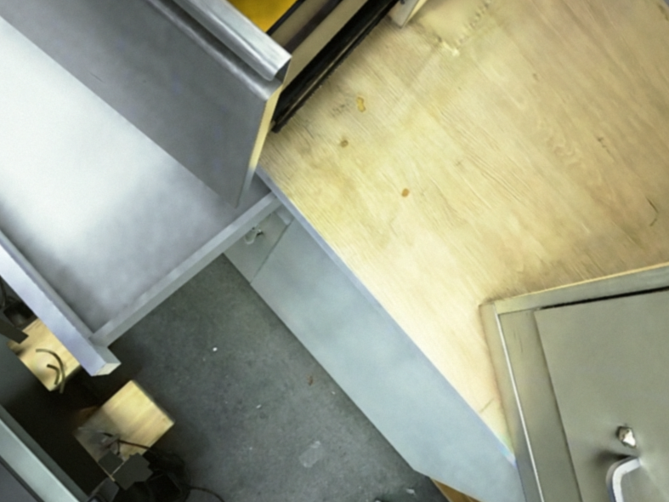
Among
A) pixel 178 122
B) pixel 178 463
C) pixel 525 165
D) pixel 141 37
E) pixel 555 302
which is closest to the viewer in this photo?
pixel 141 37

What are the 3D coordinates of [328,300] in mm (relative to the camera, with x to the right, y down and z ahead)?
(-9, 79, 938)

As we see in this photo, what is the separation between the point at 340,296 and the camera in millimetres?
866

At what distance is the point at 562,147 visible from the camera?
0.767 m

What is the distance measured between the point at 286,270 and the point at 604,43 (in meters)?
0.604

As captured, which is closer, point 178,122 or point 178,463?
point 178,122

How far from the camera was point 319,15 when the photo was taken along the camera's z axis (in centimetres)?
46.3

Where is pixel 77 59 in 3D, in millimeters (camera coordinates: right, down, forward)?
(-232, -173, 540)

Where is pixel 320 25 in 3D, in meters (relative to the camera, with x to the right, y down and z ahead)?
(-0.011, -0.181, 0.470)

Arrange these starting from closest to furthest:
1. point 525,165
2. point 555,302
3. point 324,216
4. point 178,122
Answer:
point 178,122 → point 555,302 → point 324,216 → point 525,165

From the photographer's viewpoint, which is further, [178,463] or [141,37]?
[178,463]

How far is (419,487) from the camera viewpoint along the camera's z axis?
1.529 m

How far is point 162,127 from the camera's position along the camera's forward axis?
0.539 m

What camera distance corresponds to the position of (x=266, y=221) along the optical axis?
901mm

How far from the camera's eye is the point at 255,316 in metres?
1.516

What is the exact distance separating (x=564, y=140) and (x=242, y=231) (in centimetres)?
44.1

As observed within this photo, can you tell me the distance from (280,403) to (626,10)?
113.1 cm

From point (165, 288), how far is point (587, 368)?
0.455m

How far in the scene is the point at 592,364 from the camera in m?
0.498

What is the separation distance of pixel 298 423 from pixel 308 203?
0.954m

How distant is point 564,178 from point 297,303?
22.44 inches

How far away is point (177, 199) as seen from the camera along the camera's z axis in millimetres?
782

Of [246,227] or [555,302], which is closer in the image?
[555,302]
